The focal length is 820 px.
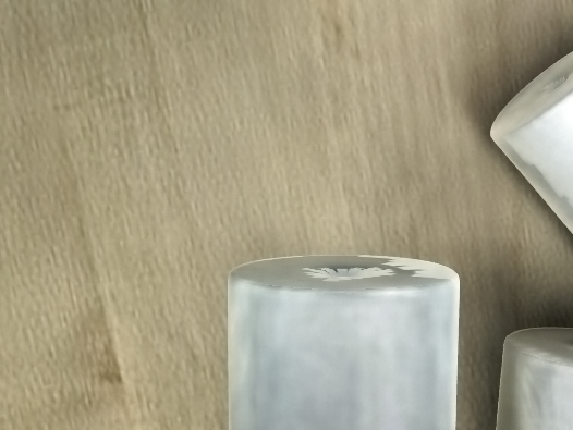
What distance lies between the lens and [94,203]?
17.1cm

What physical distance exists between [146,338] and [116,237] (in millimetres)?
22

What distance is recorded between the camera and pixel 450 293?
0.106 m

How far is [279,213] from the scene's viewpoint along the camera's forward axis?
0.563 feet

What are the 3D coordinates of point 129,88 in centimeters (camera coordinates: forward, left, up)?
(16.8, 3.2, 2.6)

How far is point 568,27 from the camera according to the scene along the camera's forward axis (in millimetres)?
169

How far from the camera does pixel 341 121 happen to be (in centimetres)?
17.0

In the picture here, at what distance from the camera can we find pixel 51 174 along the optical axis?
0.557 feet

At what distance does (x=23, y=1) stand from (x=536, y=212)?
0.371 feet

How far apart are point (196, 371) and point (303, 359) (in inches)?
3.10

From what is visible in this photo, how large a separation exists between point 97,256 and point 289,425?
3.23 inches

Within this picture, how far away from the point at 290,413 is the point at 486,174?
3.44 inches

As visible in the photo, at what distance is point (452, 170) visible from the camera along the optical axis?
0.563 feet

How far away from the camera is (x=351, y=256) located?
0.412ft

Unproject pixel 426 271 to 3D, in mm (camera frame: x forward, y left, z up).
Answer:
(113, -19, -8)

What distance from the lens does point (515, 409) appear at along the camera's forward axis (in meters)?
0.154

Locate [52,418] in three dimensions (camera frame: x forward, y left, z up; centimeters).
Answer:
(17.5, 5.0, -4.4)
